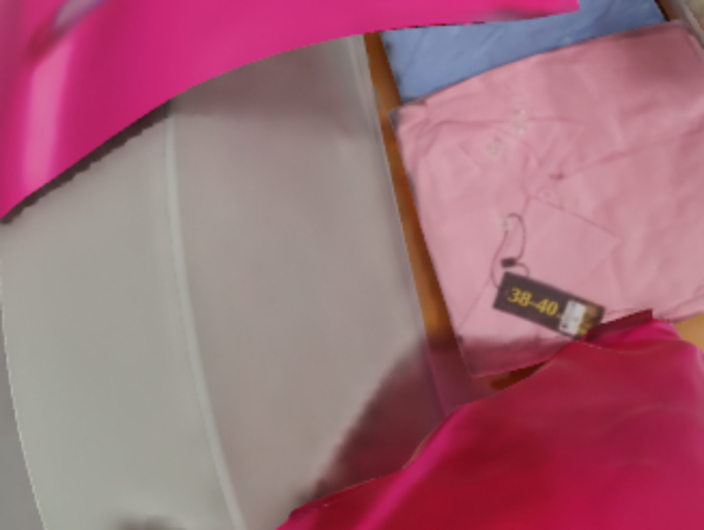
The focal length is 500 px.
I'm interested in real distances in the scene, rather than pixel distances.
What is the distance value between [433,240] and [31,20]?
33.0 cm

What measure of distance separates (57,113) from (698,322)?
47.9 centimetres

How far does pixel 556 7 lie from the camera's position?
151mm

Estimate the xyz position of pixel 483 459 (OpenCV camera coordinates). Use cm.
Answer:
(5.4, 8.5, 19.8)

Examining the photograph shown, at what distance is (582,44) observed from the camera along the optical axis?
0.38m

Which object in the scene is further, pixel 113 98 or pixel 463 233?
pixel 463 233

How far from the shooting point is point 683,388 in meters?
0.22

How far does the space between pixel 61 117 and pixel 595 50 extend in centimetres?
40.6

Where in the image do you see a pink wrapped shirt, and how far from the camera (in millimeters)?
(554, 158), 375 millimeters

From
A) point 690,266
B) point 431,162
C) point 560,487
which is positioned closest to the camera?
point 560,487

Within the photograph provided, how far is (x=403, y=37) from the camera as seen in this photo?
0.47 metres

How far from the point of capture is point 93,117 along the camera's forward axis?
0.567 feet

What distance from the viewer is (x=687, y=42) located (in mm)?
342

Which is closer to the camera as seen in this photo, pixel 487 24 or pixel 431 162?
pixel 431 162

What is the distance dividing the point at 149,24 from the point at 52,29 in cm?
7.0

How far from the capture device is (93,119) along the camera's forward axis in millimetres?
173

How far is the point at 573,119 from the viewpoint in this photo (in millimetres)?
373

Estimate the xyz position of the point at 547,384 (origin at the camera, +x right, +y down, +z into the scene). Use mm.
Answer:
(109, 69, 259)
